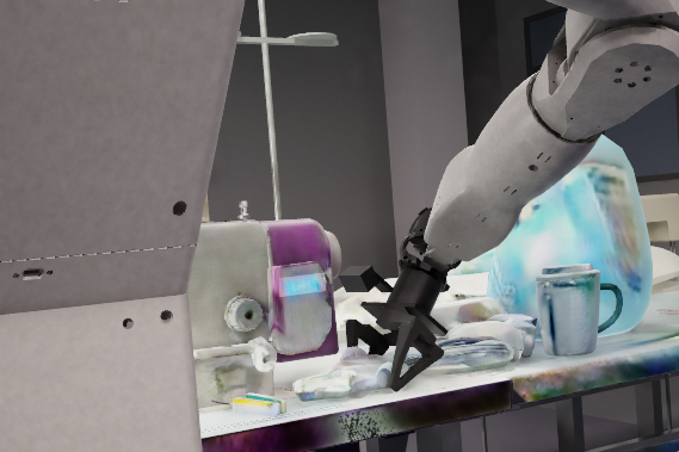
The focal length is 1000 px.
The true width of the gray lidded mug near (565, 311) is 0.12 meters.
